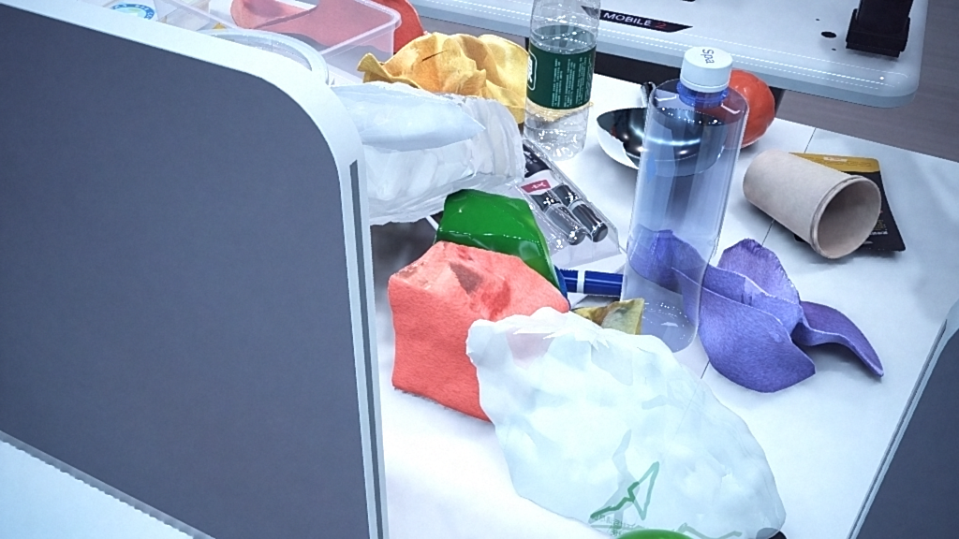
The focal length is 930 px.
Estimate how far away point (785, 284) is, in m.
0.652
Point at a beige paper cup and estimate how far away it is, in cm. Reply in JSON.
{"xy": [779, 196], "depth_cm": 79.1}
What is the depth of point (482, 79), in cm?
90.3
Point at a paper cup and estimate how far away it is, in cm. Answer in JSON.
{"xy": [832, 237], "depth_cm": 80.2}
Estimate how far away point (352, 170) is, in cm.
33.0
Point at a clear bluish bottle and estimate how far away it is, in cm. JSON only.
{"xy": [676, 254], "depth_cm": 63.4}
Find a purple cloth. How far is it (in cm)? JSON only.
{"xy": [762, 314], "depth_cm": 63.4}
